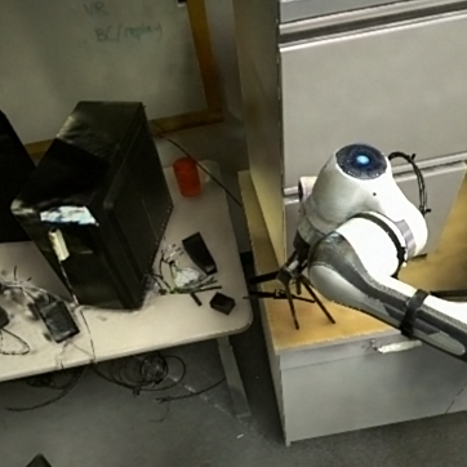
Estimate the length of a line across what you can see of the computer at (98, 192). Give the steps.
Actual span ≈ 43.5 cm
Opposite edges: (51, 144), (157, 252)
Span in pixels = sqrt((157 - 51)^2 + (252 - 144)^2) = 151 px
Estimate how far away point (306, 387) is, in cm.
130.8
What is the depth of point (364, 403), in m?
1.480
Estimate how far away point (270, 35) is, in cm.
69.7
